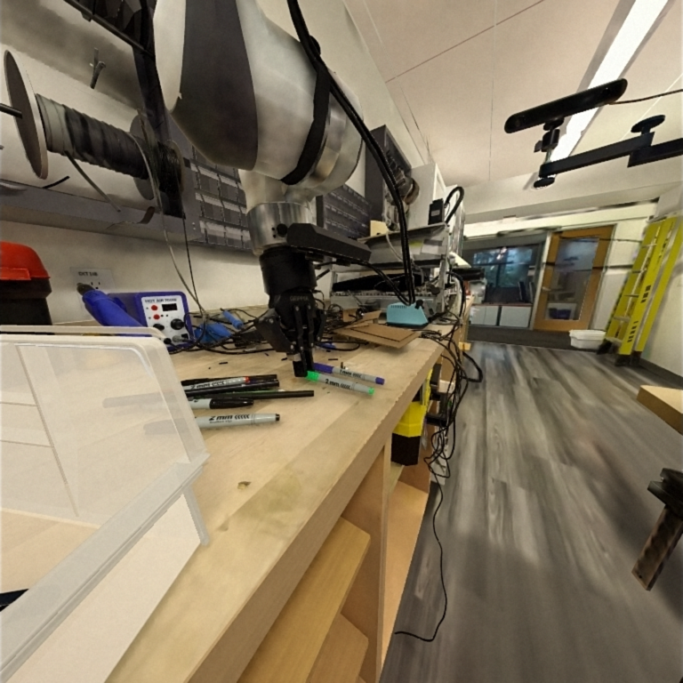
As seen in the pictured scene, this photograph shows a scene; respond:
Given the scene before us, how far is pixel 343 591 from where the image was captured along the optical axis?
337mm

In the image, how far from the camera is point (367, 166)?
1.624 m

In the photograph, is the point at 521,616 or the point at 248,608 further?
the point at 521,616

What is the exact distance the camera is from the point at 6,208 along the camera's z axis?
0.386m

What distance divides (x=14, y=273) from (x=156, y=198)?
293 mm

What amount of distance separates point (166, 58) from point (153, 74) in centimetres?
78.6

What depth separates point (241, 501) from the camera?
154 mm

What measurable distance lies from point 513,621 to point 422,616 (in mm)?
293

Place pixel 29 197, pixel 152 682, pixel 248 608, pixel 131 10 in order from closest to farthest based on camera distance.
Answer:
pixel 152 682, pixel 248 608, pixel 29 197, pixel 131 10

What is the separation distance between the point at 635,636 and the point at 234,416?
1.407 m

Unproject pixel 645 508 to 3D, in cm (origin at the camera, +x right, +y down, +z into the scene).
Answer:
(148.4, 81.5, 107.6)

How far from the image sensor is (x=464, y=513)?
1.066m

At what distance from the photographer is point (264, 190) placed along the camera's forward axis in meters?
0.264

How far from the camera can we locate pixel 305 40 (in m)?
0.166

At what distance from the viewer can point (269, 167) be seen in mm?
209

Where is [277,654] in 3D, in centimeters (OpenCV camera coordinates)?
(-8.2, 39.9, 28.1)

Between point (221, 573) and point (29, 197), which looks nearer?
point (221, 573)
